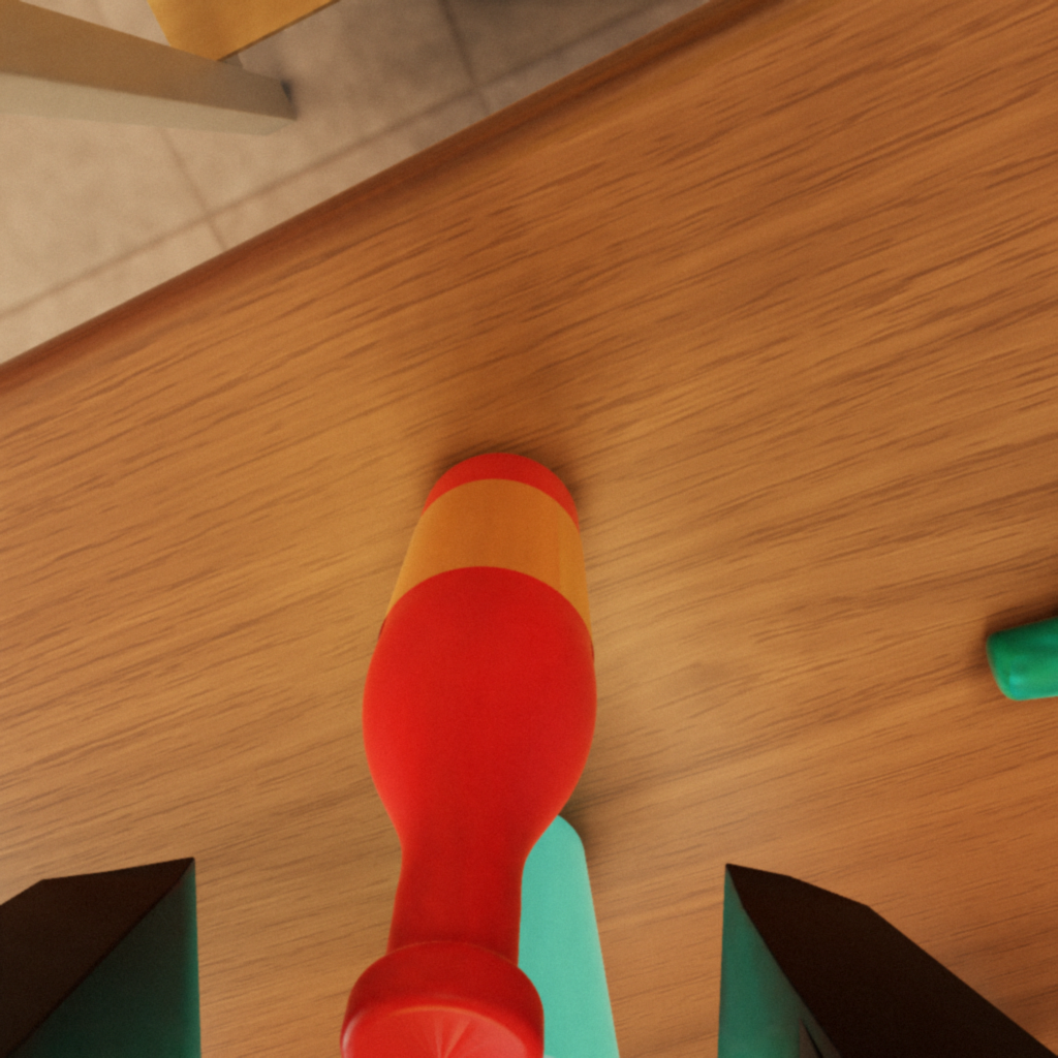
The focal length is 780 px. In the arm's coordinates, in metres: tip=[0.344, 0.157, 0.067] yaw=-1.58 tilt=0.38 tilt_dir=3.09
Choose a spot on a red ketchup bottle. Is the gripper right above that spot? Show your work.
Red ketchup bottle: pixel (522, 717)
Where the gripper would land: (503, 540)
Offset right in the picture ≈ 0.006 m
Offset up in the picture ≈ 0.014 m, after correcting for the viewing angle (in raw pixels, the point is below the landing spot)
Picture right, in the arm's axes = (cos(yaw), sin(yaw)) = (cos(-1.58), sin(-1.58)) = (-0.009, -1.000)
Picture up, in the arm's axes = (-sin(yaw), cos(yaw)) = (1.000, -0.009)
Move = offset right × picture right + offset up × picture up = 0.006 × (-0.009, -1.000) + 0.014 × (1.000, -0.009) = (0.014, -0.006) m
New position = tip + move = (0.344, 0.157) + (0.014, -0.006) = (0.358, 0.151) m
Distance to move = √(0.014² + (-0.006)²) = 0.015 m
Lined up (within 0.02 m)? 0.015 < 0.02, so yes
